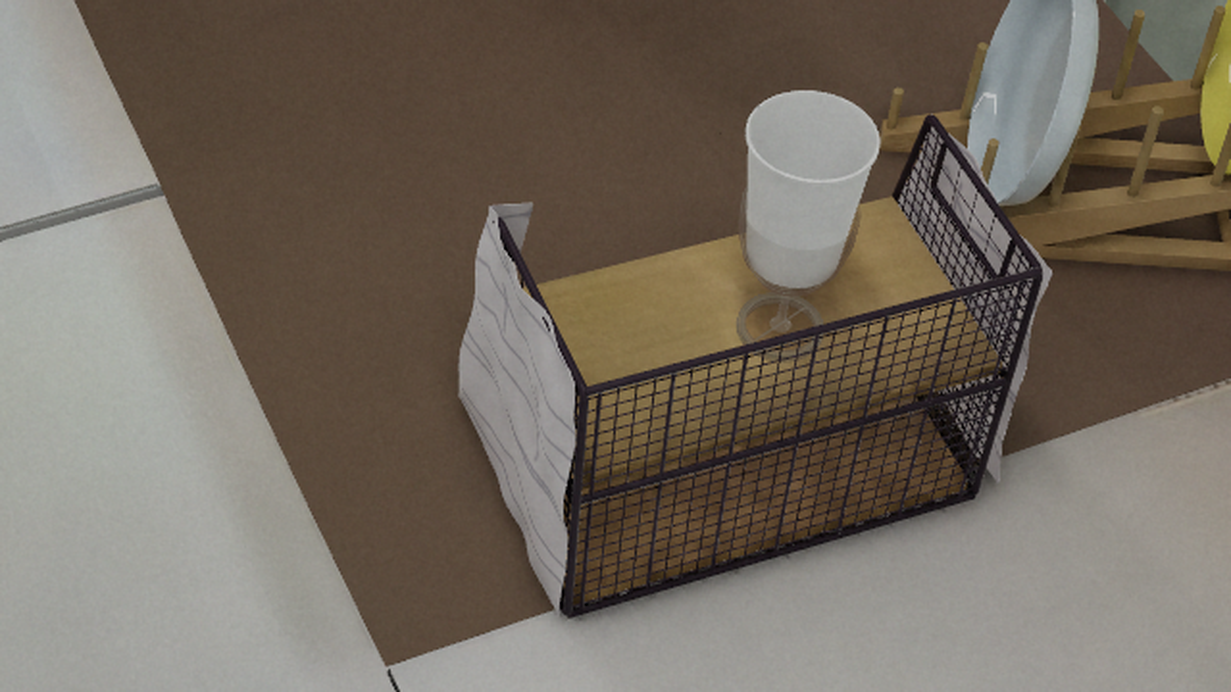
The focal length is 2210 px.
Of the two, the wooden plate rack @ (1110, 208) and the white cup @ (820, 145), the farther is the wooden plate rack.
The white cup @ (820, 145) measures 0.07 metres across.
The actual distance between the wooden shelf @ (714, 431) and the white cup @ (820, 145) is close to 0.19 metres.
